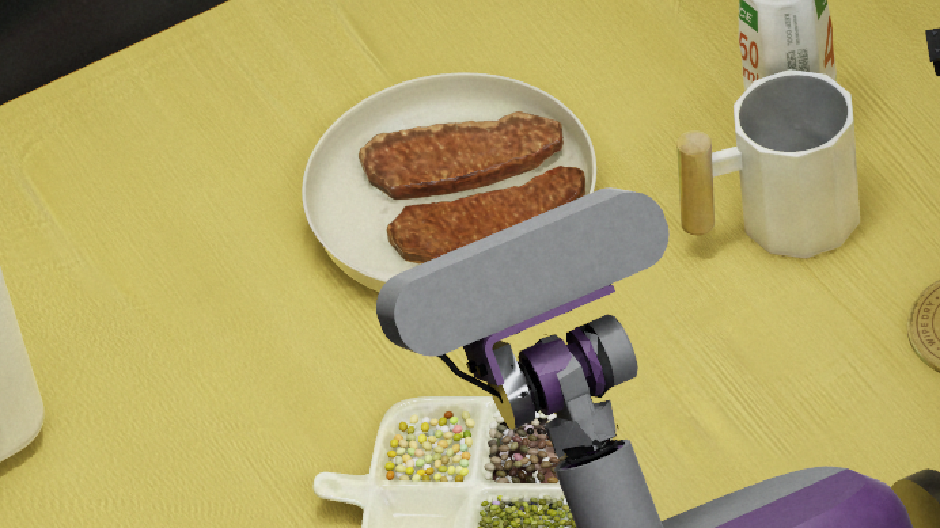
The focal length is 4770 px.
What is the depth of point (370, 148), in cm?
340.9
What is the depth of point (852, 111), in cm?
324.5
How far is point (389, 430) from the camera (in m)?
3.23
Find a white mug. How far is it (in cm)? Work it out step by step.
Position in the image: (814, 186)
Edge pixels: (677, 171), (856, 160)
Span in the image = sqrt((856 - 677)^2 + (171 - 160)^2) = 179 px
Actual span: about 12.4 cm
Depth = focal length * actual span / span in the image = 4770 * 12.4 / 179 = 330.4 cm
